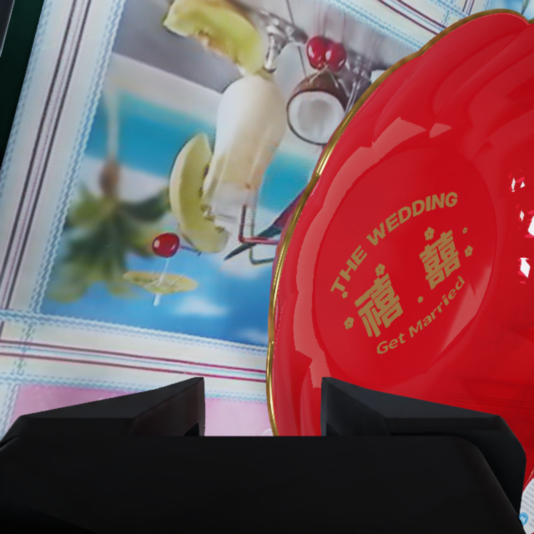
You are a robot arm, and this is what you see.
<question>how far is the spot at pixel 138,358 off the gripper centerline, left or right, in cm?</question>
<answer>Left by 4.3 centimeters</answer>
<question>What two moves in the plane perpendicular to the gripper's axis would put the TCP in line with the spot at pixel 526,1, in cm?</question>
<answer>Right by 11.4 centimeters / up by 11.6 centimeters</answer>
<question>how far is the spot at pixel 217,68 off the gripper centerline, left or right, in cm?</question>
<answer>Left by 1.5 centimeters</answer>
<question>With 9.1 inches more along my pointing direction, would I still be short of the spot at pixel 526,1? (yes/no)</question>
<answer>No</answer>
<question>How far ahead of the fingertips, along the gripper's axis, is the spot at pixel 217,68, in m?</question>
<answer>Around 0.063 meters</answer>
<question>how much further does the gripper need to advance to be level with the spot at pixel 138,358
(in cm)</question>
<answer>Around 4.7 centimeters</answer>
